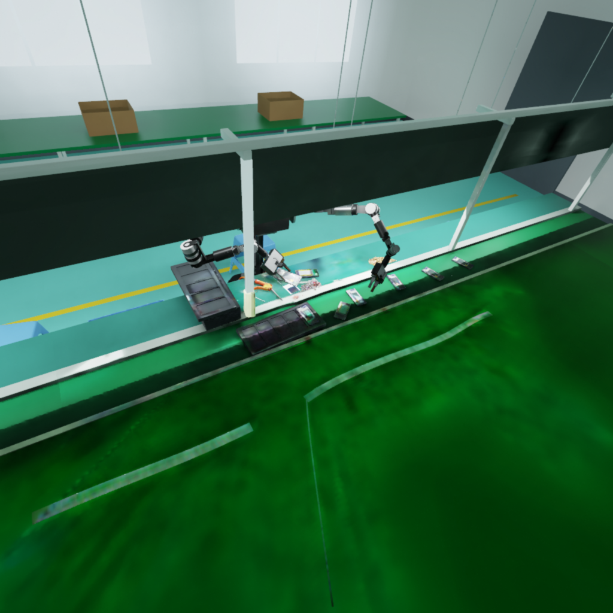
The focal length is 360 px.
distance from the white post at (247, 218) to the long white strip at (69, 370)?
~1.23 m
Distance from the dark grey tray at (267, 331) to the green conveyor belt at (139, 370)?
~0.74 m
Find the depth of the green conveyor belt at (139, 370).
~1.94 m
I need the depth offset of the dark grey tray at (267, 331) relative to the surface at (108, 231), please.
~0.62 m
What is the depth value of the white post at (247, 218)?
~1.76 m
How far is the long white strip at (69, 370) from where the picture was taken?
~1.88 m
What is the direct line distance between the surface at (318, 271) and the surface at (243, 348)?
~0.87 m
